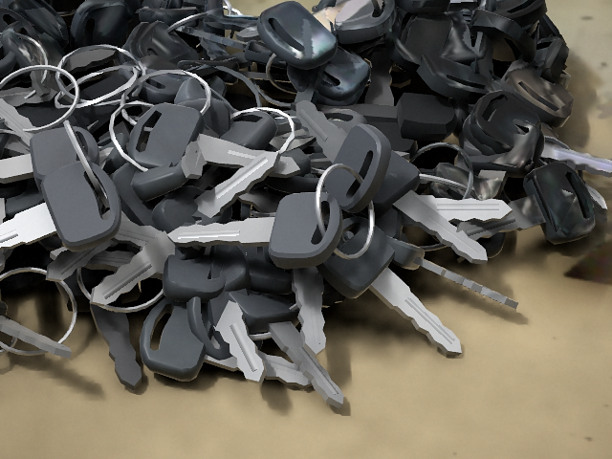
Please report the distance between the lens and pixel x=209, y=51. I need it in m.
Around 0.695 meters.
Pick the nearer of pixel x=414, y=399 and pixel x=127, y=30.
Closer: pixel x=414, y=399
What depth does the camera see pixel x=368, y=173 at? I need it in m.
Somewhere near 0.622 meters.
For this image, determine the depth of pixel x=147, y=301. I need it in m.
Looks like 0.641 meters.
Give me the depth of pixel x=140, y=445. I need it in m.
I'd say 0.600 meters.
